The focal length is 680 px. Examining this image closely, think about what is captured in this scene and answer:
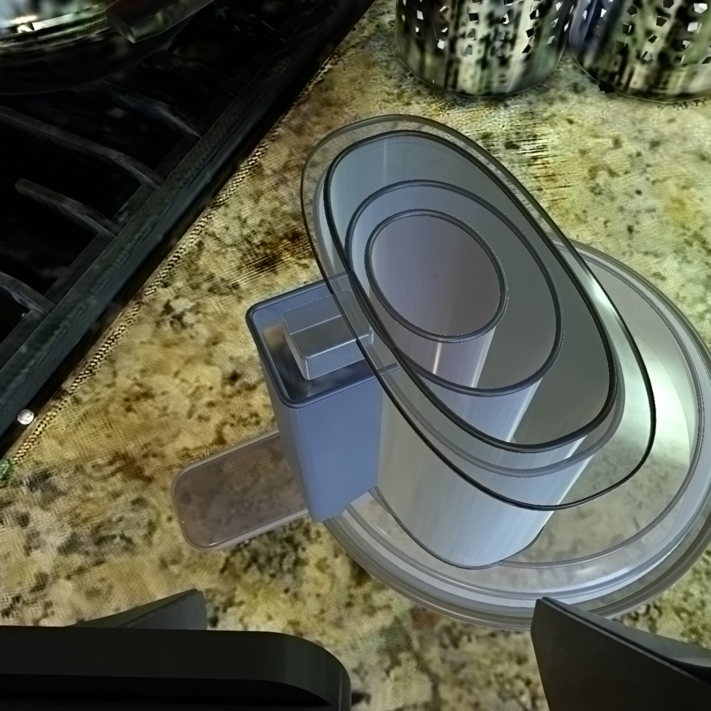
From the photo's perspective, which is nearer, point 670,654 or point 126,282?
point 670,654

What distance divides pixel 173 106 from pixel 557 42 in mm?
250

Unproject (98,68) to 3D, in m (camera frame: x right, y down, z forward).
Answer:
(-0.147, -0.164, 0.389)

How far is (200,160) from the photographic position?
0.41 metres

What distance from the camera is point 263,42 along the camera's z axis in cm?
47.6

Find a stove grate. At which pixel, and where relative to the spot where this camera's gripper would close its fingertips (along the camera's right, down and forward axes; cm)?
[172,180], offset (-11.1, -16.1, 25.0)

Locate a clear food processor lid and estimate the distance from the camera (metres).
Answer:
[482, 429], 0.183 metres

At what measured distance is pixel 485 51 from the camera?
16.89 inches

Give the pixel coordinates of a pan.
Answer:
[140,21]

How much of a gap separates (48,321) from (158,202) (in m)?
0.09

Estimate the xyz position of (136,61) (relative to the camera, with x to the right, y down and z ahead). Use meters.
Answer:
(-0.133, -0.179, 0.416)

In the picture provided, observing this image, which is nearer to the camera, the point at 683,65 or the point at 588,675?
the point at 588,675

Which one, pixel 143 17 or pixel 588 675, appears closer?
pixel 588 675

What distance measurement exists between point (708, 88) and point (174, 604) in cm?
47.1

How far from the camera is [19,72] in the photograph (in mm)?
369

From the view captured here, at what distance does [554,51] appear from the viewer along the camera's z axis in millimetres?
449

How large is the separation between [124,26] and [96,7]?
0.07 m

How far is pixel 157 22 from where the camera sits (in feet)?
1.02

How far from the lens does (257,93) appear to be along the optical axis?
0.44 metres

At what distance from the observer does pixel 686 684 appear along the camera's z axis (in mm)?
85
